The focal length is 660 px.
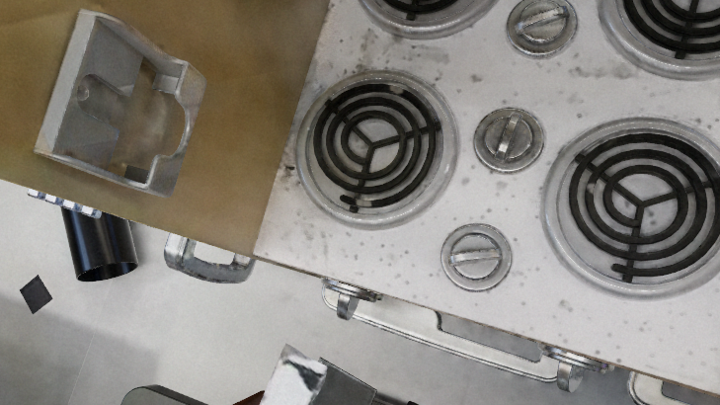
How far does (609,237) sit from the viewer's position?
48.8cm

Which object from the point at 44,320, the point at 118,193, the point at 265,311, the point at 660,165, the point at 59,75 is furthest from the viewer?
the point at 44,320

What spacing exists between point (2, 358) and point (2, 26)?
3.830ft

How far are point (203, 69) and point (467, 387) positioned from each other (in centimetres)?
77.5

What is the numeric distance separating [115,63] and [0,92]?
62mm

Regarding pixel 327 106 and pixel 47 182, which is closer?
pixel 47 182

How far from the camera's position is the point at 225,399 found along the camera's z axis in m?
1.110

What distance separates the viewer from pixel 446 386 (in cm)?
104.3

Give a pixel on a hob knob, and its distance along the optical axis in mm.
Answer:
(503, 144), 511 mm

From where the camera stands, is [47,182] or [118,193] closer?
[47,182]

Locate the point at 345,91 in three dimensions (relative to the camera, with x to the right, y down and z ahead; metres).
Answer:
(-0.013, -0.091, 0.548)

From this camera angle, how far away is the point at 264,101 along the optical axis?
0.506m

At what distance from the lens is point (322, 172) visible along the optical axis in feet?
1.803

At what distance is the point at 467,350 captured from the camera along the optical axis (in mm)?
631

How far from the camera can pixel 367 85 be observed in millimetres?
544

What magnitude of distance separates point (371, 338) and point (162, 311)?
387 mm

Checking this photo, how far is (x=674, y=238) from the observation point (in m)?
0.487

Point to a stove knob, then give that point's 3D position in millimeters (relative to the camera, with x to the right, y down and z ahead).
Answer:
(465, 256), at (78, 40, 500)

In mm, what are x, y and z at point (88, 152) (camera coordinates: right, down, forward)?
(-129, -24, 306)
